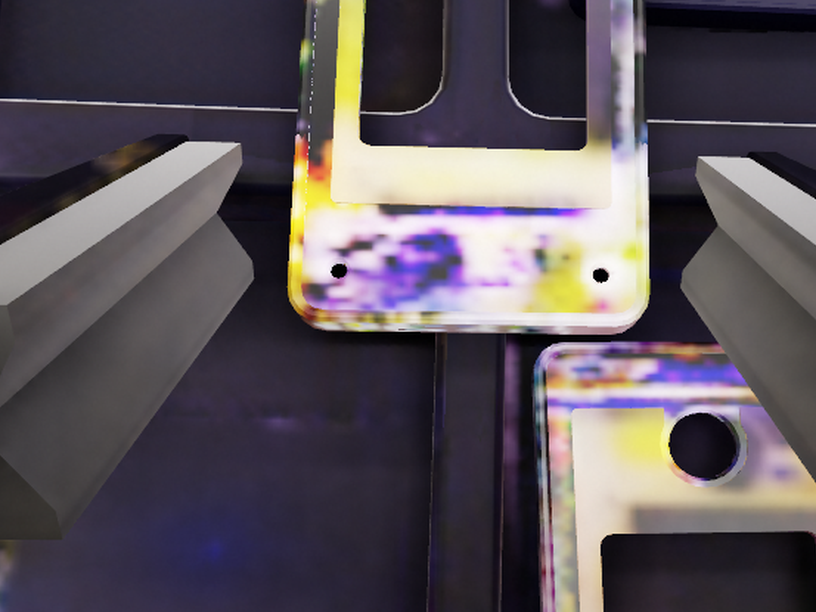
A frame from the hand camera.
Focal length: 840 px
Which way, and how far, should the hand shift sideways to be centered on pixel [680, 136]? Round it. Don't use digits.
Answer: Right by three centimetres
